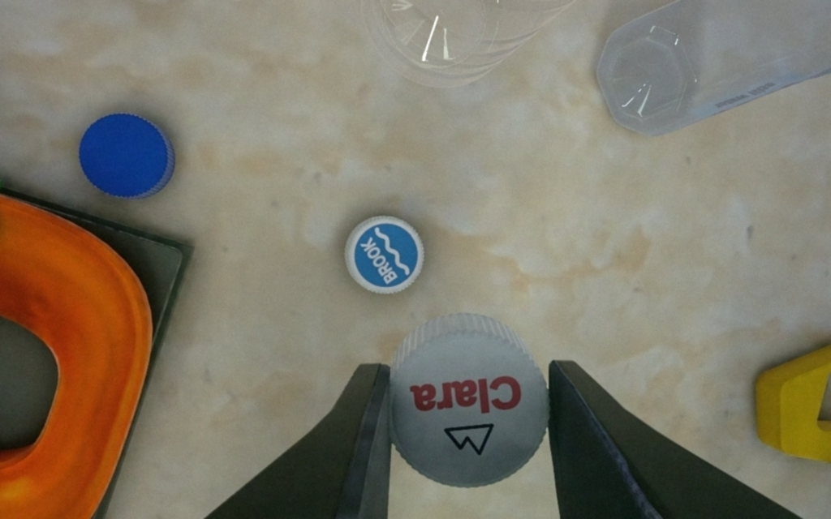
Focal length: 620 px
What is the depth gap between the gripper fingertips and the blue bottle cap located at <116, 139>, along the approach direction only? Answer: Roughly 10.9 cm
How far do I shift left or right to line up with the blue bottle cap located at <116, 139>? Answer: 11.5 cm left
